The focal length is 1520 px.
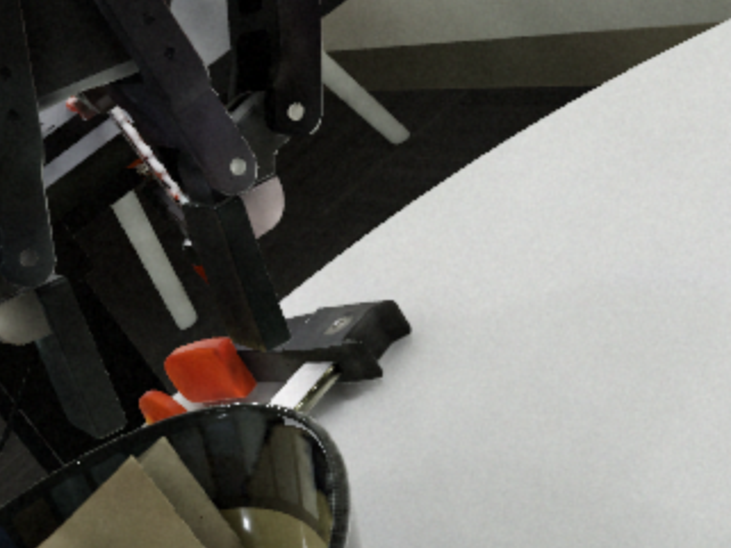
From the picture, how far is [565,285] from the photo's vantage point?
1.675ft

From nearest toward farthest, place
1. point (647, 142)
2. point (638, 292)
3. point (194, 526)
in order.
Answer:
point (194, 526) → point (638, 292) → point (647, 142)

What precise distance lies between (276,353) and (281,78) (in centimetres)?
22.5

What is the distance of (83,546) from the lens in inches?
16.85

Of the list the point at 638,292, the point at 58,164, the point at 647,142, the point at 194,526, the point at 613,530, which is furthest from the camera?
the point at 58,164

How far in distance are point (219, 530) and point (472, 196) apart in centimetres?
24.2

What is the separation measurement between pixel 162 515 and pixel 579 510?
113 mm

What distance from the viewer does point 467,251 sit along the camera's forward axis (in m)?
0.580

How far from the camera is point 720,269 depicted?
0.461m

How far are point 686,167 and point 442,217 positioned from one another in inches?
4.80

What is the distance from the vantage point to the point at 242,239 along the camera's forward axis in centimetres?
34.6

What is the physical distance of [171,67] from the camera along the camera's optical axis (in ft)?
1.073

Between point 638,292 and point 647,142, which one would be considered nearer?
point 638,292

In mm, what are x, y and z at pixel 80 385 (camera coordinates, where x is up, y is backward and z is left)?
(-24, -330, 62)

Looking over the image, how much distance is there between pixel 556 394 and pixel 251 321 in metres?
0.135

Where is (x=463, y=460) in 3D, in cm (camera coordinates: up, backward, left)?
(-5.6, -45.5, -2.9)

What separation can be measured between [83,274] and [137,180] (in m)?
0.058

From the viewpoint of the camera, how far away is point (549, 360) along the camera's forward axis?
0.475 metres

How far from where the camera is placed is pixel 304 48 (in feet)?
1.138

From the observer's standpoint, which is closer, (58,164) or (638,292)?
(638,292)

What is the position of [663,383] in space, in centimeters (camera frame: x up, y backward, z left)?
(-3.1, -42.8, -8.3)

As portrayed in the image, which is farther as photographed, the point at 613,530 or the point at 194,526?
the point at 194,526

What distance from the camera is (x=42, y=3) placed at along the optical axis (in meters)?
0.318
